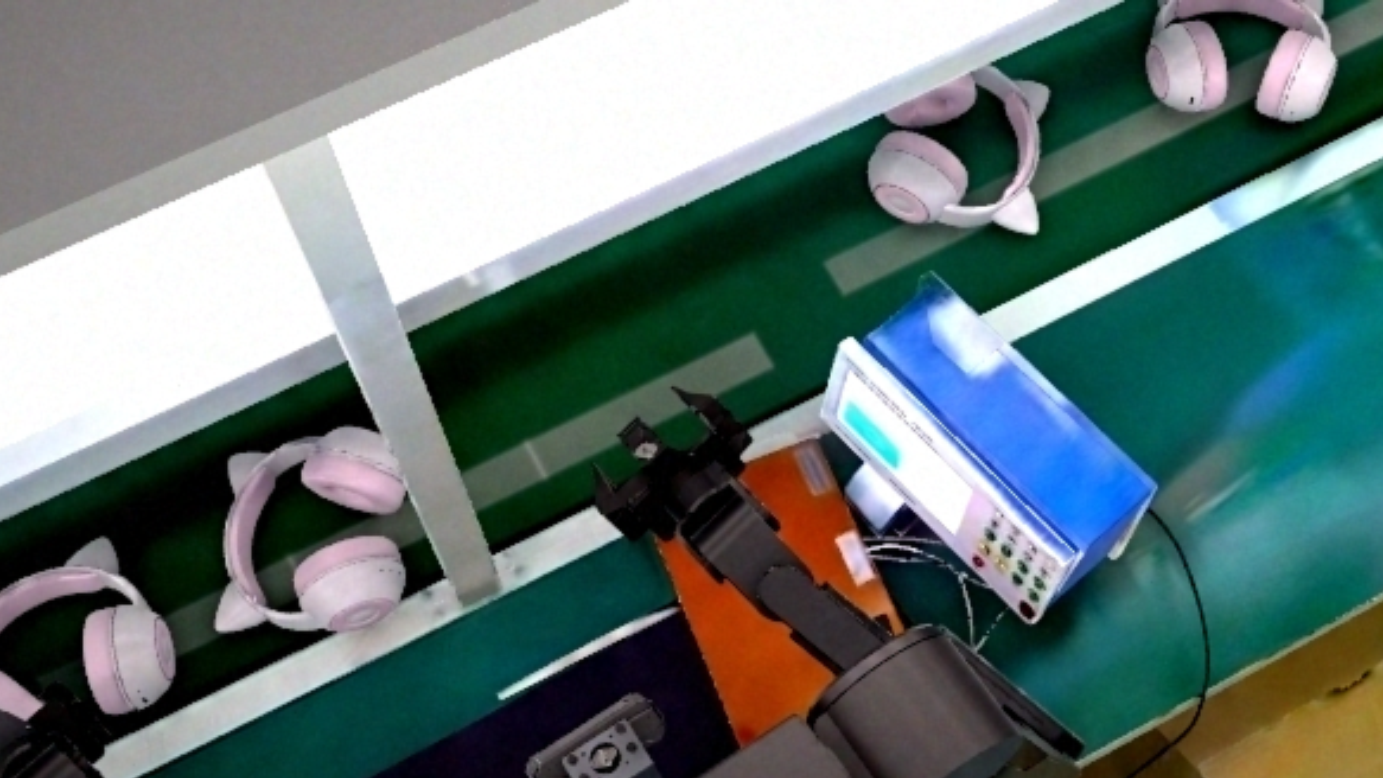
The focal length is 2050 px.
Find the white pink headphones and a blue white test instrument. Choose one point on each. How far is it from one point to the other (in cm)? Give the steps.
White pink headphones: at (1189, 84), depth: about 211.0 cm
Blue white test instrument: at (1052, 504), depth: about 180.0 cm
Gap across the image: about 46.6 cm
Depth gap = 211.0 - 180.0 = 31.0 cm
Total distance = sqrt(gap across the image^2 + depth gap^2) = sqrt(46.6^2 + 31.0^2) = 56.0 cm
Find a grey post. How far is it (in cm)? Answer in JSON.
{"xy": [442, 501], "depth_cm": 172.4}
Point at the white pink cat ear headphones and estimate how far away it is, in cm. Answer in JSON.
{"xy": [145, 653], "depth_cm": 183.7}
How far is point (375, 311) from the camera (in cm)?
142.3
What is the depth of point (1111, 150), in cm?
215.9
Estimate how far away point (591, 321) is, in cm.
206.4
